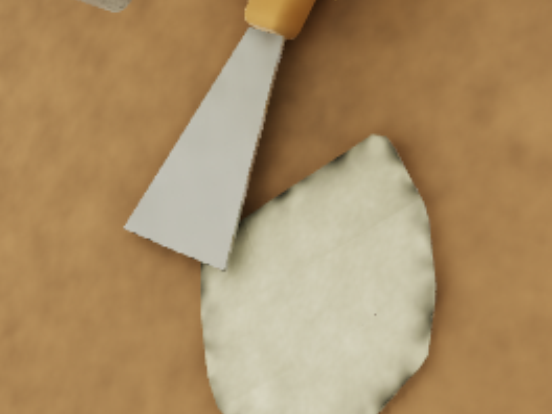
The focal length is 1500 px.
How wide does the off-white irregular sheet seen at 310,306 measure? (in mm)
About 109 mm.
Between the off-white irregular sheet seen at 310,306 and the putty knife seen at 178,197, how far is it? (in mm)
Straight line: 83 mm.
The putty knife — depth? (in mm)
Approximately 631 mm.
